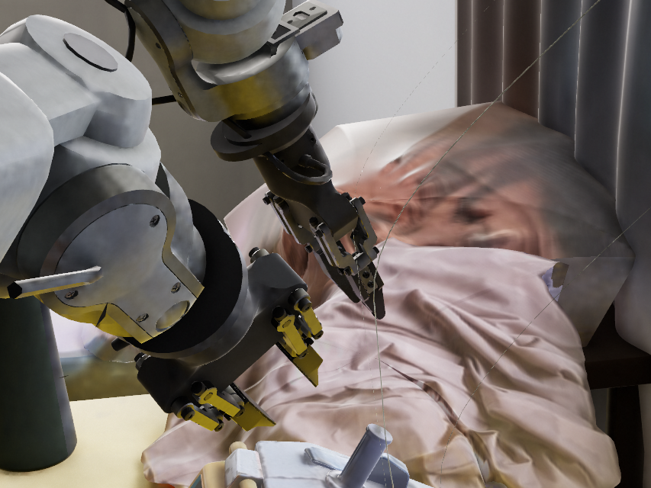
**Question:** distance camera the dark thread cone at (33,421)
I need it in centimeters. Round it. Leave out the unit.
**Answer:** 114

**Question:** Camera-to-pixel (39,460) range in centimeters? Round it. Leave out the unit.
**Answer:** 115

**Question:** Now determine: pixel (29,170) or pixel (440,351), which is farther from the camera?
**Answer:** pixel (440,351)

